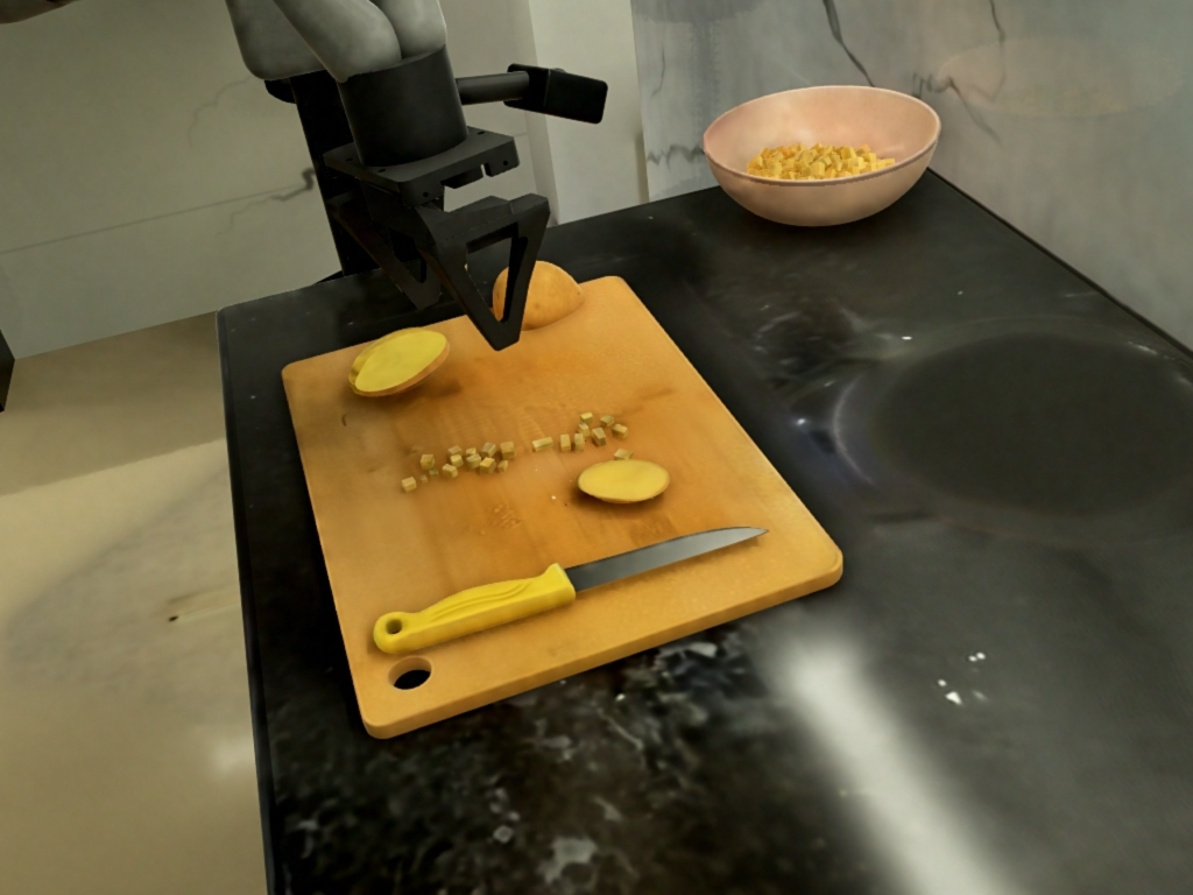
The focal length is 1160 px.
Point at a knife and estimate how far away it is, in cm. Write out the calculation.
Position in the image: (473, 613)
Edge pixels: (374, 639), (750, 527)
Span in pixels = √((750 - 374)² + (639 - 527)²) = 392 px
Physical span ≈ 19.0 cm
Depth = focal length · physical span / span in pixels = 1160 · 19.0 / 392 = 56.2 cm
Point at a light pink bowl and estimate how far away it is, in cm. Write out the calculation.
Position in the image: (867, 115)
Edge pixels: (706, 155), (931, 155)
Span in pixels = 931 - 706 = 225 px
Physical span ≈ 16.6 cm
Depth = focal length · physical span / span in pixels = 1160 · 16.6 / 225 = 85.6 cm
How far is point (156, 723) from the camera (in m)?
1.674
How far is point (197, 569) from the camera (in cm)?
193.6
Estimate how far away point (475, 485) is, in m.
0.638
